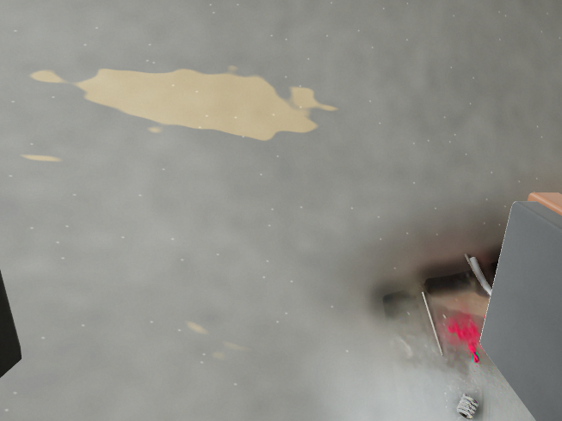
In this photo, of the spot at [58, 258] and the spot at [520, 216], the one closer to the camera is the spot at [520, 216].
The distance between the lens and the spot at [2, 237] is eight hundred twenty-three millimetres.
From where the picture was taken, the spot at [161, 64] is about one thousand forty-one millimetres away.
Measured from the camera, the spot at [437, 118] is one thousand forty-six millimetres away.
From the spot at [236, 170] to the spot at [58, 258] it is three hundred seventy-three millimetres.
